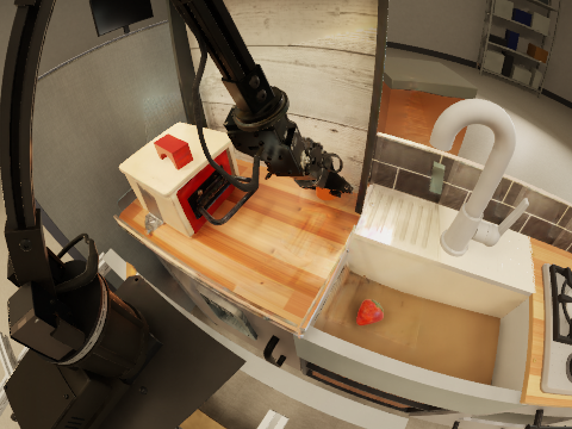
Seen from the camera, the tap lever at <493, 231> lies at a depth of 28.3 centimeters.
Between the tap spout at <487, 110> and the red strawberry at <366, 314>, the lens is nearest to the tap spout.
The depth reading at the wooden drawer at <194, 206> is 37.4 centimeters.
